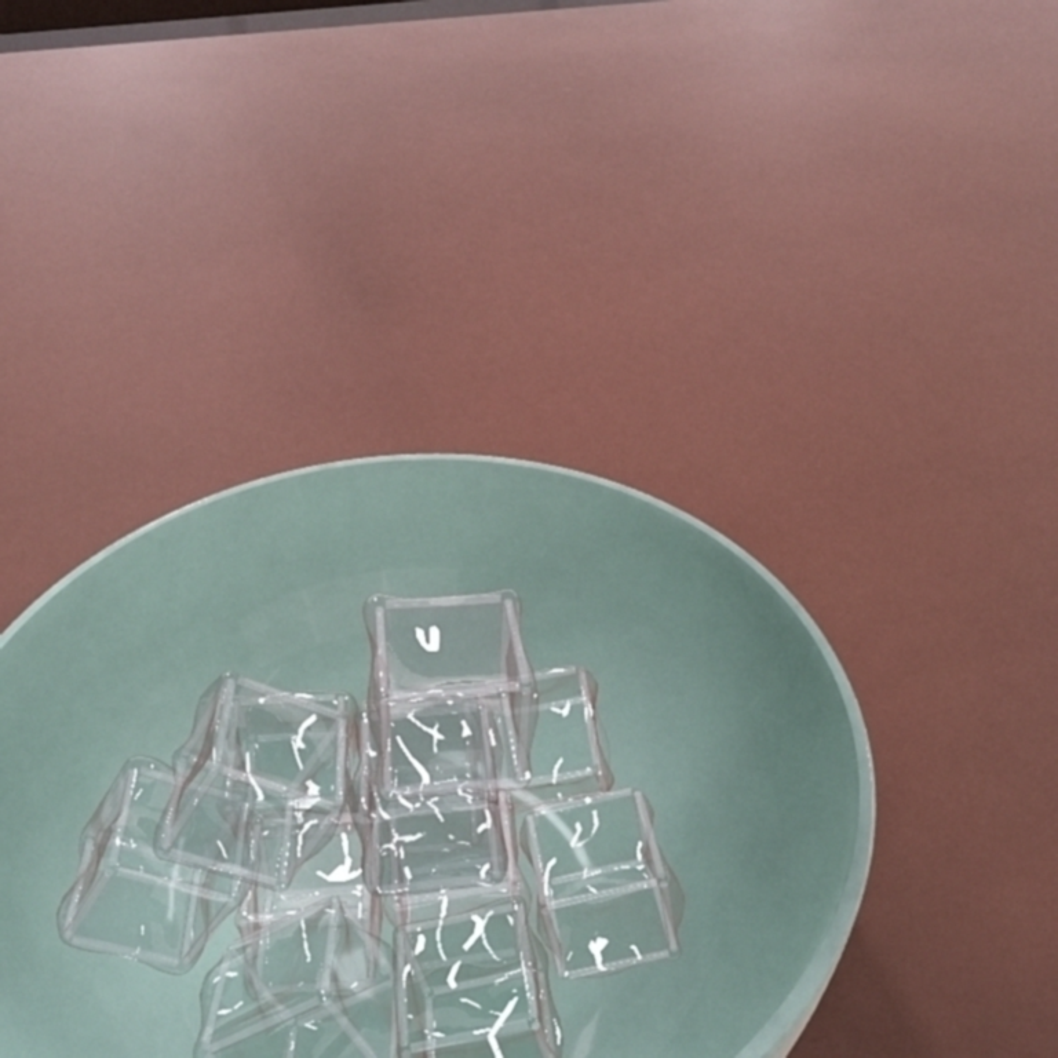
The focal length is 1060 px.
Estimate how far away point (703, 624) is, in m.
0.195
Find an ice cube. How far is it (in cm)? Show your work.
Position in the image: (291, 777)
Opposite edges: (231, 878), (283, 691)
Size in pixels = √((283 - 231)² + (878 - 691)²) = 194 px
Real size ≈ 2.8 cm
Depth = focal length × real size / size in pixels = 1060 × 2.8 / 194 = 15.3 cm
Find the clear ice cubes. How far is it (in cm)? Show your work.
Position in the image: (473, 718)
Opposite edges: (447, 596), (456, 794)
Size in pixels = √((456 - 447)² + (794 - 596)²) = 198 px
Real size ≈ 2.8 cm
Depth = focal length × real size / size in pixels = 1060 × 2.8 / 198 = 15.0 cm
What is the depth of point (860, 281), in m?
0.411
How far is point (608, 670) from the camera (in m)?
0.212
